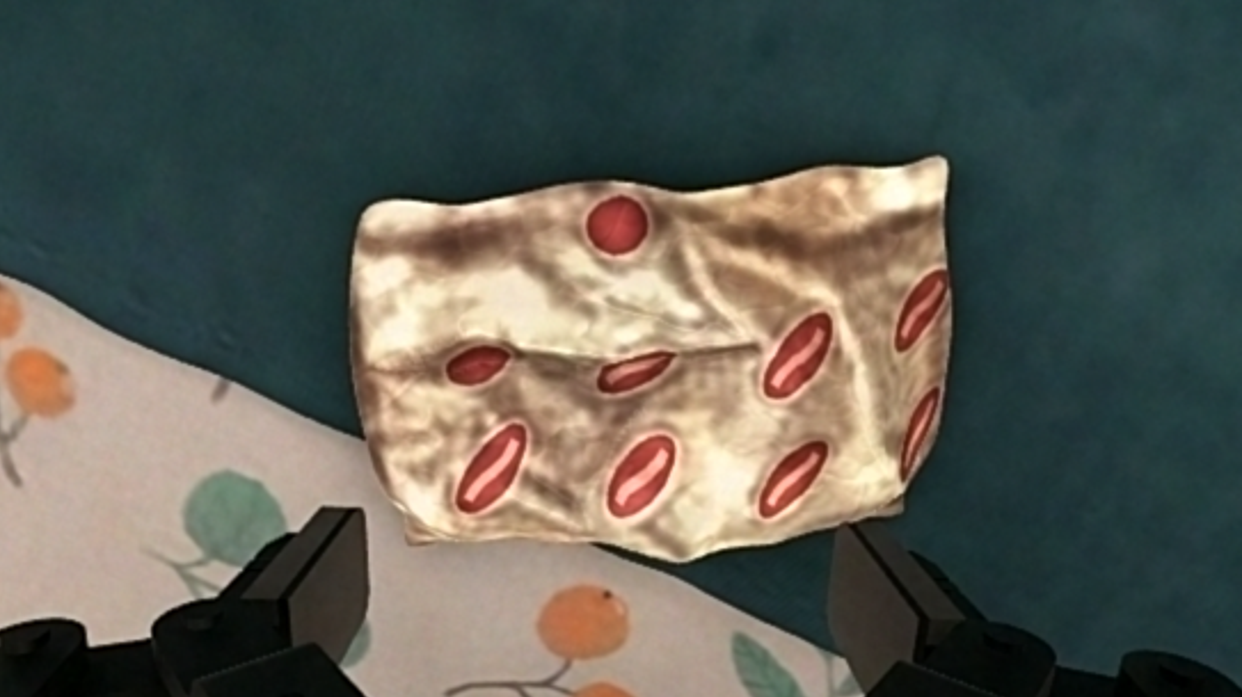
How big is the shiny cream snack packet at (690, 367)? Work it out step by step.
Real size ~ 15.4 cm
Edges: (355, 392), (949, 348)
Size in the image = sqrt((949 - 355)**2 + (392 - 348)**2) = 596 px
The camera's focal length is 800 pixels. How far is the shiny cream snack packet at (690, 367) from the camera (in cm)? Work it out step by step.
Distance from the camera = focal length * real size / size in the image = 800 * 15.4 / 596 = 20.7 cm
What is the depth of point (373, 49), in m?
0.203
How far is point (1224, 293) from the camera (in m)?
0.216
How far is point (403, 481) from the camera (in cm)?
20.8
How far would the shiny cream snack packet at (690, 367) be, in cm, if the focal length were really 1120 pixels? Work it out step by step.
Distance from the camera = focal length * real size / size in the image = 1120 * 15.4 / 596 = 28.9 cm
